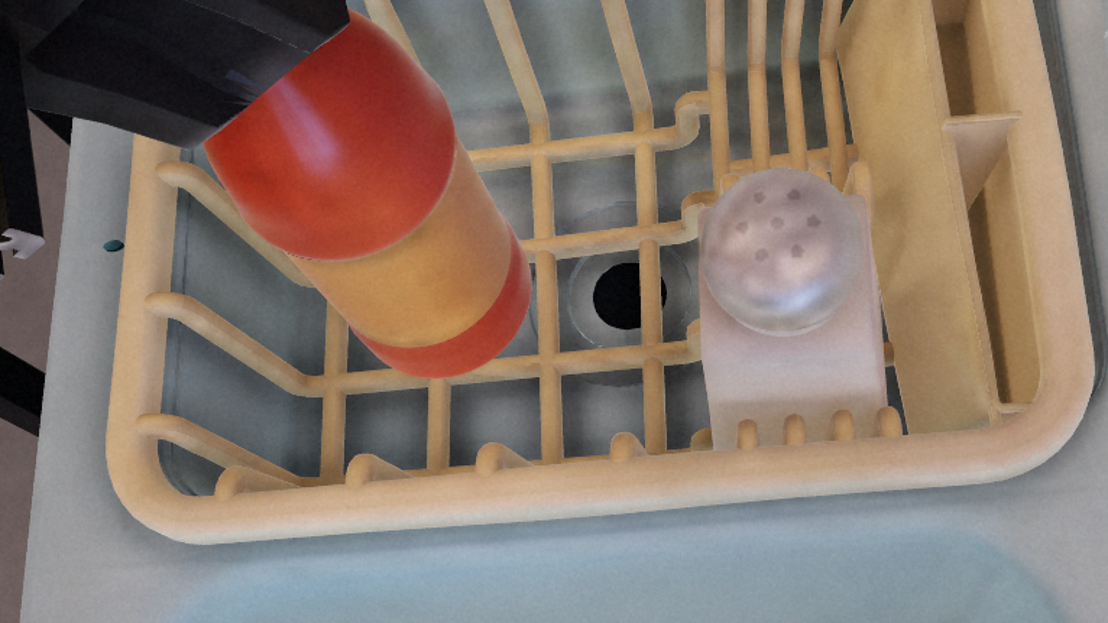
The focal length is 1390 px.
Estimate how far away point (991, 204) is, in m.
0.29
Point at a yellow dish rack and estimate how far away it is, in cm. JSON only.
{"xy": [968, 377], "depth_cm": 25.2}
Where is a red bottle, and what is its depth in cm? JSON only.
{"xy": [327, 159], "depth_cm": 17.9}
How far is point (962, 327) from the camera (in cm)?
25.3
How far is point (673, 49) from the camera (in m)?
0.33
